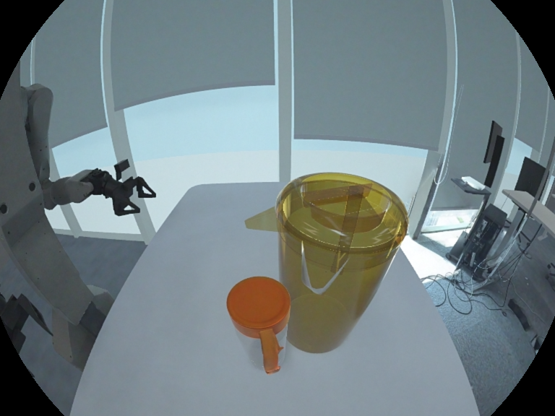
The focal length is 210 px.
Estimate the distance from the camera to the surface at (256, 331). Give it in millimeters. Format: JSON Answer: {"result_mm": 177}
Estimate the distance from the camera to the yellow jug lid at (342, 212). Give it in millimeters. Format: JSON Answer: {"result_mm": 207}
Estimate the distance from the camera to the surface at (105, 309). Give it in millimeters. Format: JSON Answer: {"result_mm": 714}
